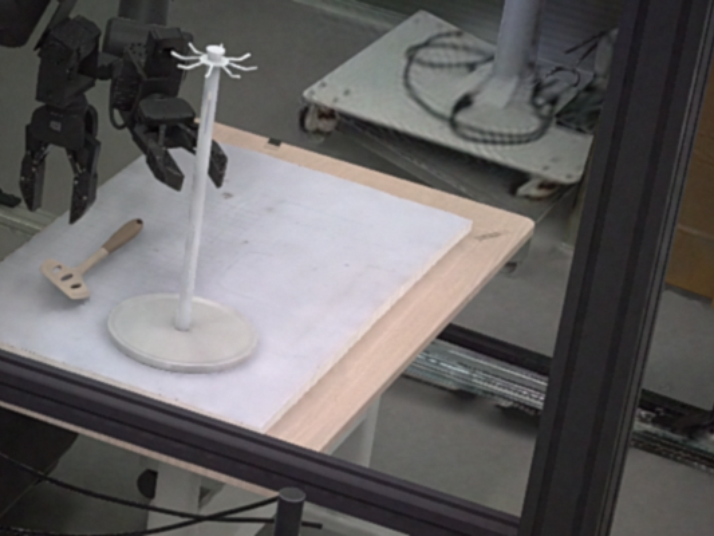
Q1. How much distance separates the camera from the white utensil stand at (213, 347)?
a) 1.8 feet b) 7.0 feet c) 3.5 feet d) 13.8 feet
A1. d

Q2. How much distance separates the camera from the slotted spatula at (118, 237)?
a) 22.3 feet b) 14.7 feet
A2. b

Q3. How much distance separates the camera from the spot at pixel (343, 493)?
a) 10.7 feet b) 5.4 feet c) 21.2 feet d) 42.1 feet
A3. a

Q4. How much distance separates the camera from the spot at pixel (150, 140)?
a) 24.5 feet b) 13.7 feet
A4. b

